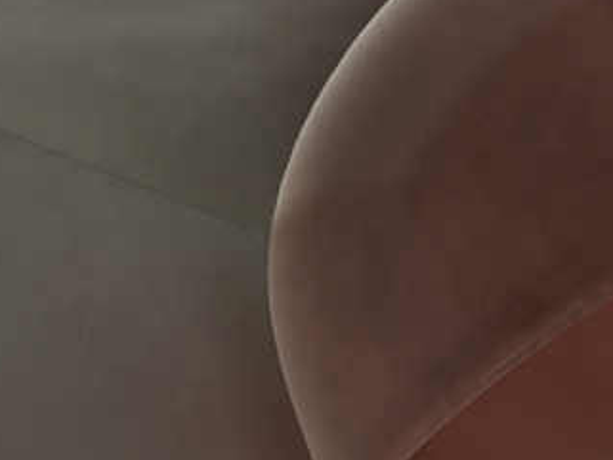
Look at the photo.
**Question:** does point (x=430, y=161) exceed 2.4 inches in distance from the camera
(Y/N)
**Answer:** Y.

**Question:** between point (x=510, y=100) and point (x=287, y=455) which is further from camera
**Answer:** point (x=287, y=455)

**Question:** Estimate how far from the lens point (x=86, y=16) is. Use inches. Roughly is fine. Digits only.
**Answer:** 6

